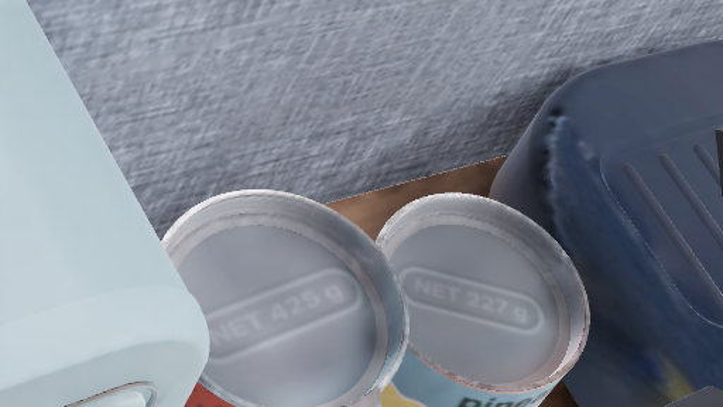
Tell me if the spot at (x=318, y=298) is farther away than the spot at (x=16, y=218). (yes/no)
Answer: Yes.
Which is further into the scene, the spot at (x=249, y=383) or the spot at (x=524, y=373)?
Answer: The spot at (x=524, y=373).
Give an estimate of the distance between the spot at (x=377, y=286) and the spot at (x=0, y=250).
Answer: 0.140 m.
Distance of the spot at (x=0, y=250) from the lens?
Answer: 0.288 m.
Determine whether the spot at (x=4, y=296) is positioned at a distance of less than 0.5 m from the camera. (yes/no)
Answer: Yes.
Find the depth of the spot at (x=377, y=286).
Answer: 0.408 m.
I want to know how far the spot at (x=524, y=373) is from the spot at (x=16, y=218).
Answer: 0.194 m.
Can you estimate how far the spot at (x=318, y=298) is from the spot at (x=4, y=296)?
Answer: 0.130 m.
